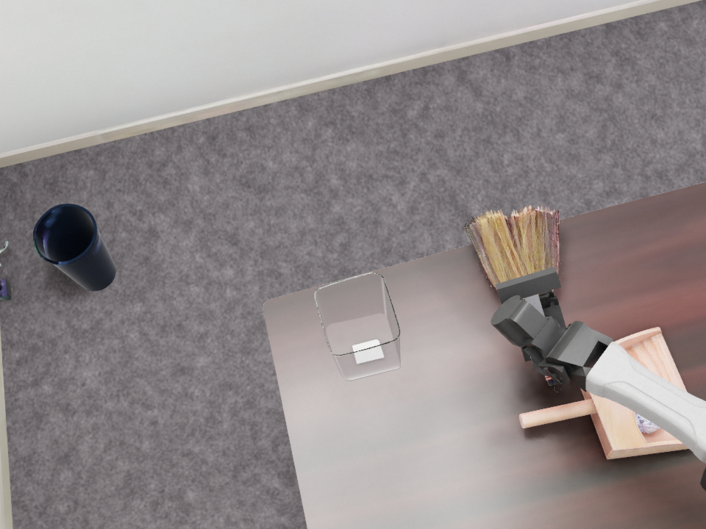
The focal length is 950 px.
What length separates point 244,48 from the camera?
2.46 meters

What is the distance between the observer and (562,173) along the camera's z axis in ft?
8.32

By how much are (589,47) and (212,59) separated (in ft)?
3.46

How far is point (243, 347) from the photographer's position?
2411 mm

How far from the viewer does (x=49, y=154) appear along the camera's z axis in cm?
267.1

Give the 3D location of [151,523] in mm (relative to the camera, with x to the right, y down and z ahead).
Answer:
(-482, 621, 2254)

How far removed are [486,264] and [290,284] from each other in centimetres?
95.2

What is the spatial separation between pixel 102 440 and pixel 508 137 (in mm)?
1331

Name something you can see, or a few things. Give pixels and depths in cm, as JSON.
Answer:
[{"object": "clear bin", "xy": [350, 315], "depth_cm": 163.7}, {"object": "broom", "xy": [518, 255], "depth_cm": 159.5}]

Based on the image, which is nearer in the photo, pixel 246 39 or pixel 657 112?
pixel 246 39

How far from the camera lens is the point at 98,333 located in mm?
2454

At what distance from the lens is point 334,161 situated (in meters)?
2.60

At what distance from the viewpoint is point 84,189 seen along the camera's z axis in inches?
103.34

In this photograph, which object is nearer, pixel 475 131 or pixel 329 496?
pixel 329 496

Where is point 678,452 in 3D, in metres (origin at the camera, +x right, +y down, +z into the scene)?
(0.517, 0.300, 1.529)

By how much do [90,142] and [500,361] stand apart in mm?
1537

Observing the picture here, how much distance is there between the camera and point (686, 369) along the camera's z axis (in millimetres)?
1580
